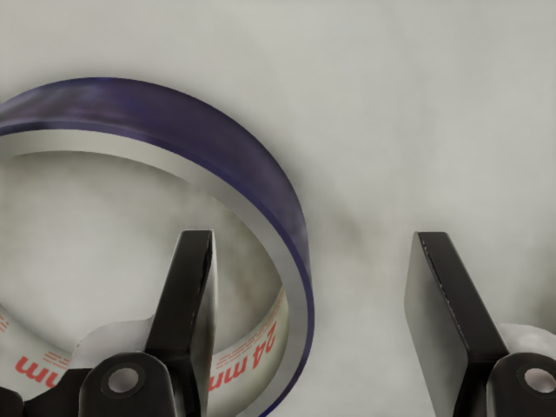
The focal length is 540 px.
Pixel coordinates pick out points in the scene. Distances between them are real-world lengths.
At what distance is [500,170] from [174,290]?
7.6 centimetres

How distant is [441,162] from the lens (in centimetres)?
12.0

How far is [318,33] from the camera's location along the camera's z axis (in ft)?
0.348

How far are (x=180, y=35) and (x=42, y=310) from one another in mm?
81

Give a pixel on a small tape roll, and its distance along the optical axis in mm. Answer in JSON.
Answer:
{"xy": [191, 148], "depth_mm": 93}

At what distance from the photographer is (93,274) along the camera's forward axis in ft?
0.442

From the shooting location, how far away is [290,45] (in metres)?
0.107

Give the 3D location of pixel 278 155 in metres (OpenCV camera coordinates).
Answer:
(0.000, -0.012, 0.119)

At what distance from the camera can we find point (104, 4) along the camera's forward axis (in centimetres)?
10.3

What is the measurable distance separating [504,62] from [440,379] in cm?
6.3

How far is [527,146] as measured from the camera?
0.118 m

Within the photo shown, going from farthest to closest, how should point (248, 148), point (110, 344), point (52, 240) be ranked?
point (52, 240) → point (248, 148) → point (110, 344)

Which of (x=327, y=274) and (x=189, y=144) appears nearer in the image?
(x=189, y=144)

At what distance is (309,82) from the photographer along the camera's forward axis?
111mm

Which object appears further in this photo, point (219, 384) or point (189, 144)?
point (219, 384)

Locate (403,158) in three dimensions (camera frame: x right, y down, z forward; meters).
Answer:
(0.028, -0.011, 0.119)

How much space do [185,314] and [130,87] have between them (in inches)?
1.83

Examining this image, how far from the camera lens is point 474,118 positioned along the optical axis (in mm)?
115
